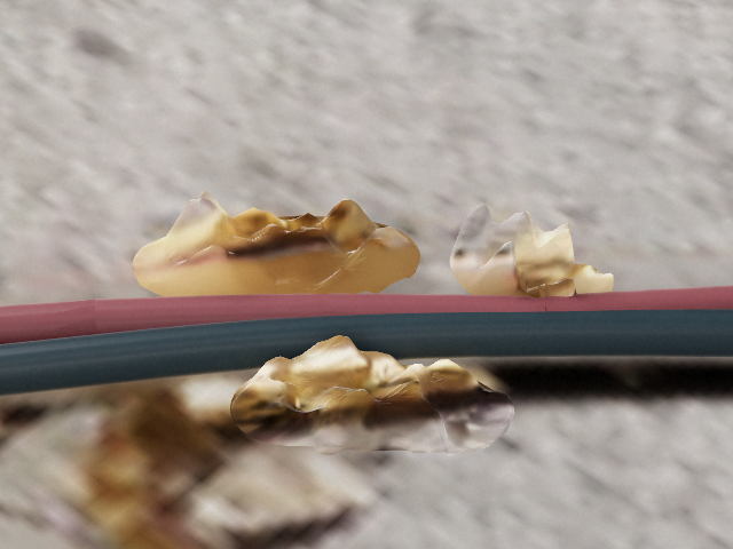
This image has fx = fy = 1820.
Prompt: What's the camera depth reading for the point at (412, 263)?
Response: 0.556 metres

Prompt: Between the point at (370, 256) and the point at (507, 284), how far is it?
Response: 0.042 metres

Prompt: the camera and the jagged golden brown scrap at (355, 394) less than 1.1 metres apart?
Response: yes

